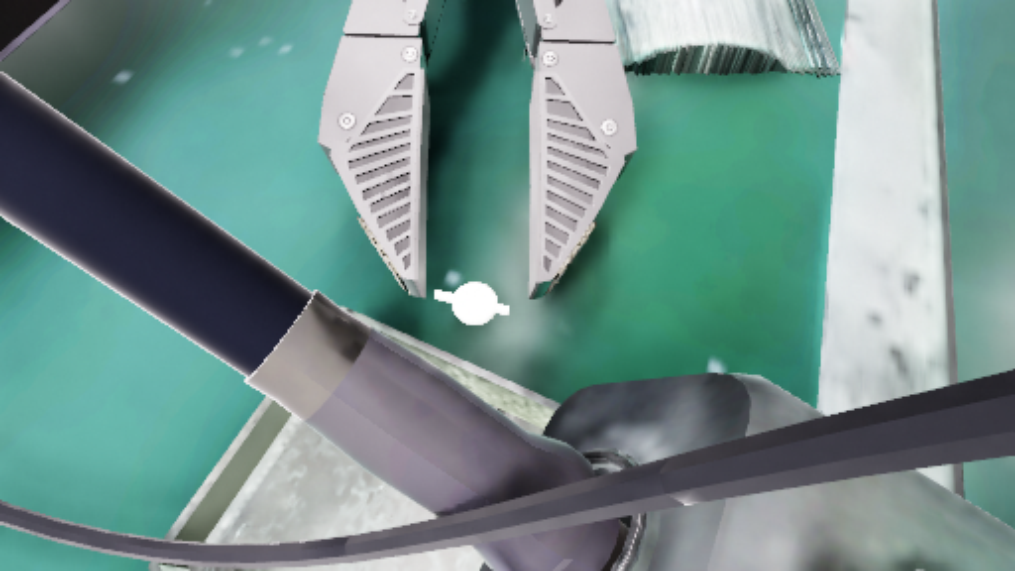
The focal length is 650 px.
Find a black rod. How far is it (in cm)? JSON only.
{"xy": [125, 228], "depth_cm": 8.4}
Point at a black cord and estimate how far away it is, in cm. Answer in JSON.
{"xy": [950, 415], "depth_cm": 3.8}
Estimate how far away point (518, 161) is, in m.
0.248
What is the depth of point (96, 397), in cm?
19.2
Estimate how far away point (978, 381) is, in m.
0.038
